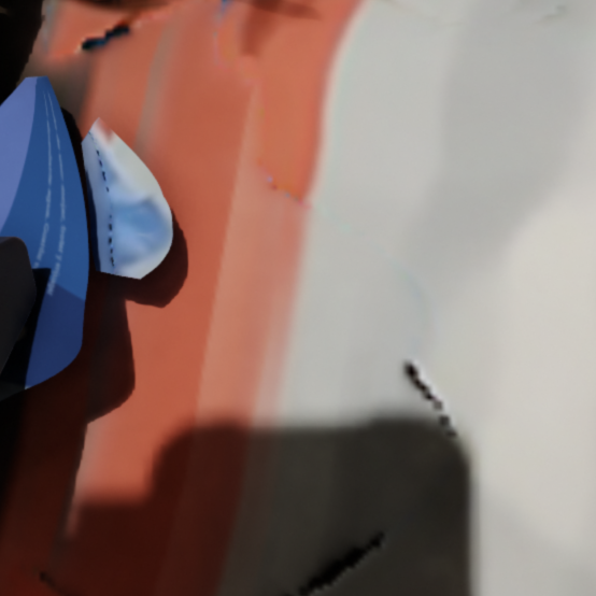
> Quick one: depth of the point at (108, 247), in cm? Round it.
11 cm
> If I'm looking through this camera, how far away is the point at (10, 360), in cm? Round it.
10 cm
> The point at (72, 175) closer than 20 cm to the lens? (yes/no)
yes
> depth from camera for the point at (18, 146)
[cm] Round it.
12 cm
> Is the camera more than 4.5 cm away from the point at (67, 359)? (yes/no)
yes
